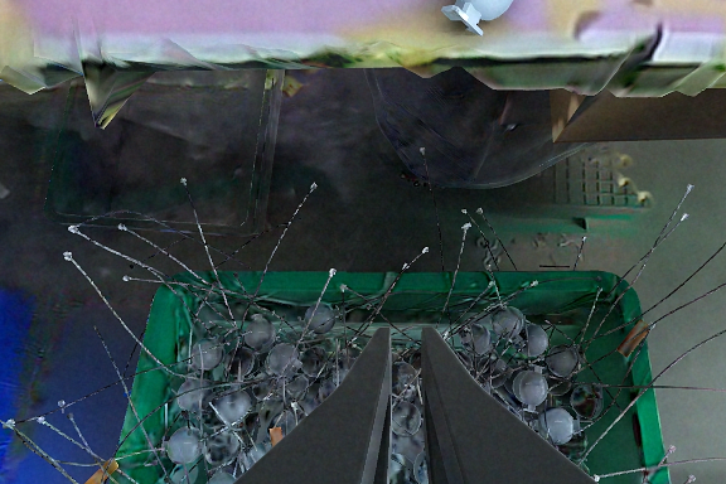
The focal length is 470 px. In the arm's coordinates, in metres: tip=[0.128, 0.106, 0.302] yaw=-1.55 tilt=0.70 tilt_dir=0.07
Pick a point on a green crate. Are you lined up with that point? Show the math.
Green crate: pixel (242, 397)
Where the gripper would land if it went straight down: (418, 337)
Gap right in the image ≈ -0.125 m
Gap up in the image ≈ -0.040 m
Image right, in the arm's axes = (cos(yaw), sin(yaw)) = (cos(-1.55), sin(-1.55)) = (0.021, -1.000)
Image up, in the arm's axes = (-sin(yaw), cos(yaw)) = (1.000, 0.021)
Move = gap right × image right + gap up × image up = -0.125 × (0.021, -1.000) + (-0.040) × (1.000, 0.021) = (-0.043, 0.124) m
New position = tip + move = (0.128, 0.106) + (-0.043, 0.124) = (0.085, 0.230) m
Length of the move = √((-0.043)² + 0.124²) = 0.131 m
Lined up (within 0.02 m)? 0.131 ≥ 0.02, so no
